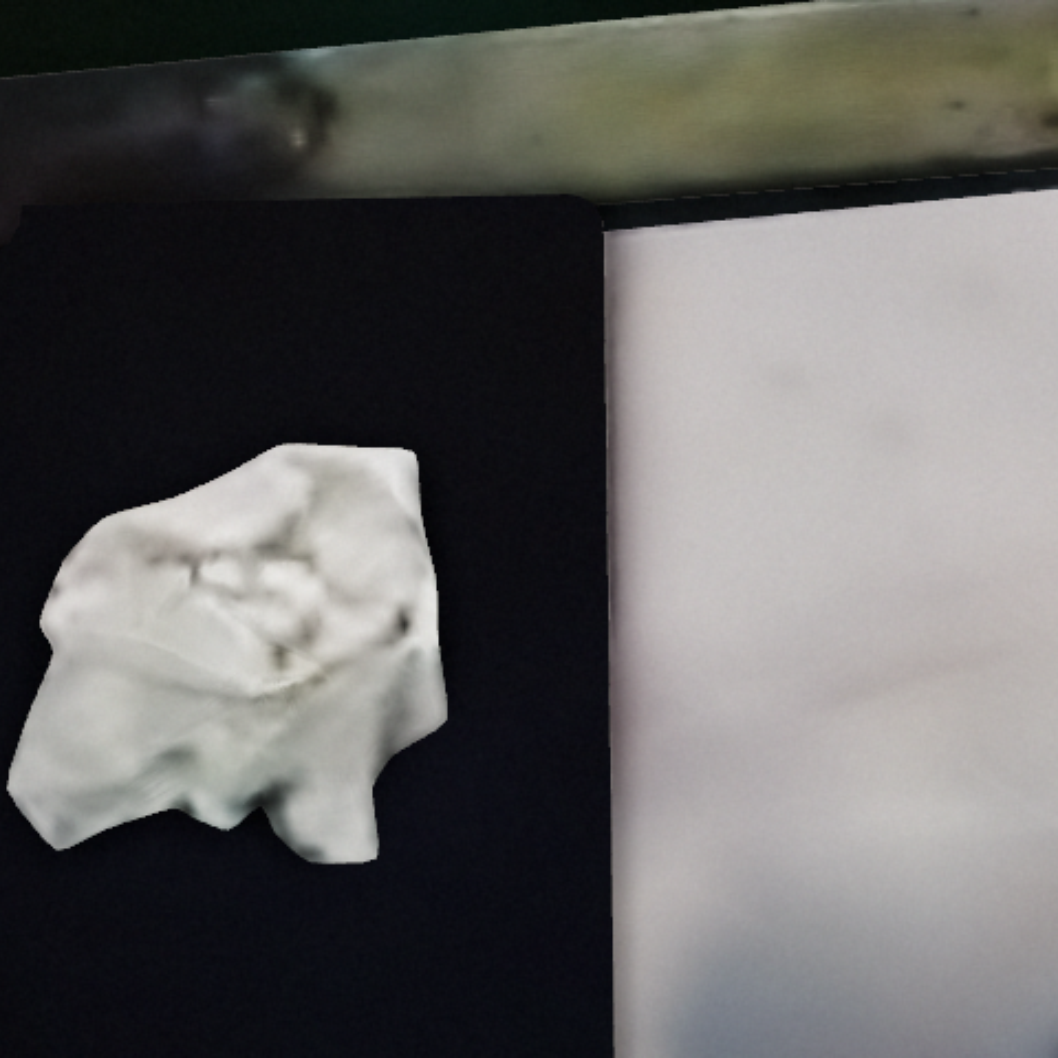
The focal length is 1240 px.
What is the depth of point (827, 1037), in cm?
39.6
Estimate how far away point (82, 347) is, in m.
0.376
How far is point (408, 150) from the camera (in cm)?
37.0
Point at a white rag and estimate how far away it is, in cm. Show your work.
Pixel: (296, 704)
Edge pixels: (48, 640), (440, 659)
Size in the image = √((440 - 48)² + (659 - 640)²) = 392 px
Real size ≈ 12.0 cm
Distance = focal length × real size / size in the image = 1240 × 12.0 / 392 = 38.0 cm
